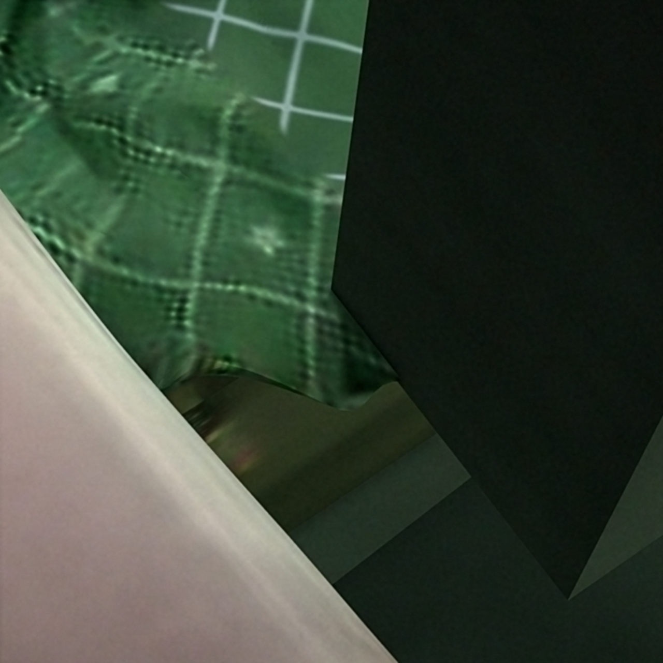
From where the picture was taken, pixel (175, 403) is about 32.6 inches away.
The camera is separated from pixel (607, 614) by 35.7 inches.
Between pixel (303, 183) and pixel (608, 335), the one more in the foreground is pixel (608, 335).
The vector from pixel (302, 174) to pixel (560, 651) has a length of 10.0 inches.
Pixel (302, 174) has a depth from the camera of 31.0 inches.
